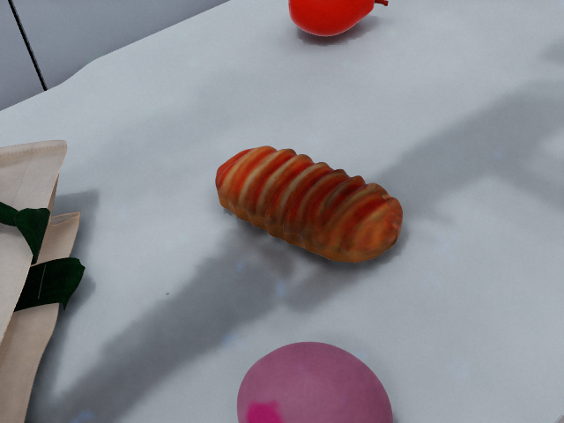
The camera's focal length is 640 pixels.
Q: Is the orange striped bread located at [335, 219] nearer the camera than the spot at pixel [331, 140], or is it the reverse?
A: the orange striped bread located at [335, 219]
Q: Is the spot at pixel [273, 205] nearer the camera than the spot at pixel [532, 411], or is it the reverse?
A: the spot at pixel [532, 411]
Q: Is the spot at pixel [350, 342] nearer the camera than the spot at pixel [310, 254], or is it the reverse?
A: the spot at pixel [350, 342]
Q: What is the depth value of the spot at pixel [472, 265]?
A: 395 millimeters
